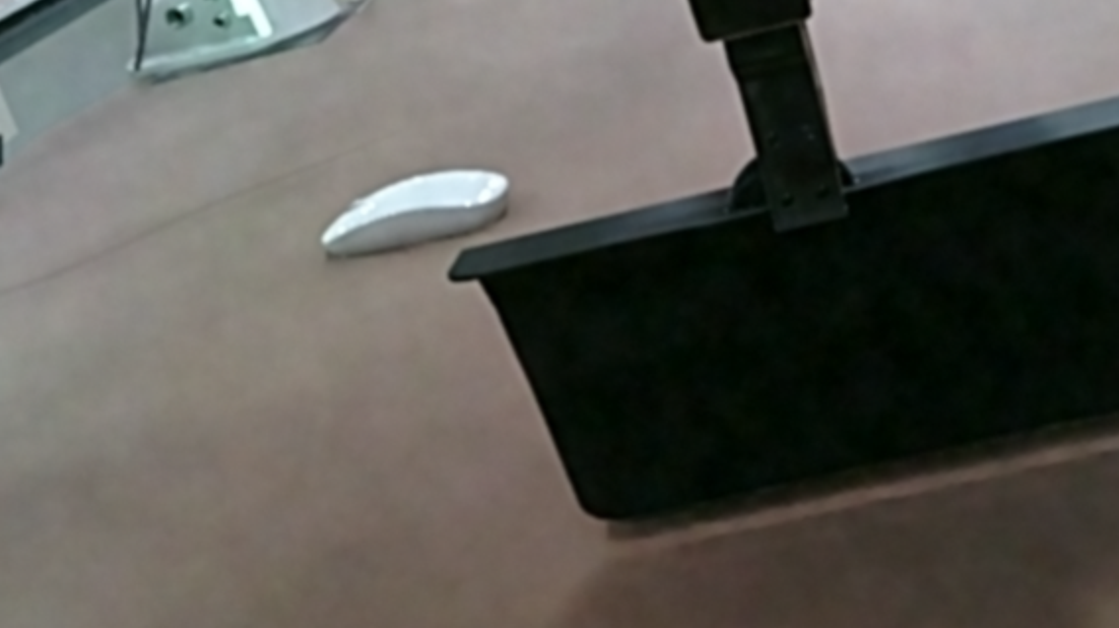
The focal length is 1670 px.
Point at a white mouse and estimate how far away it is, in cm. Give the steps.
Location: (377, 219)
Edges: (331, 227), (507, 190)
Apparent span = sqrt((507 - 331)^2 + (227 - 190)^2) = 180 px
Actual span: about 10.7 cm
Depth = focal length * actual span / apparent span = 1670 * 10.7 / 180 = 99.3 cm
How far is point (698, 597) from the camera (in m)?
0.543
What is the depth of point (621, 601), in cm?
55.3
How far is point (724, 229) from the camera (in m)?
0.497
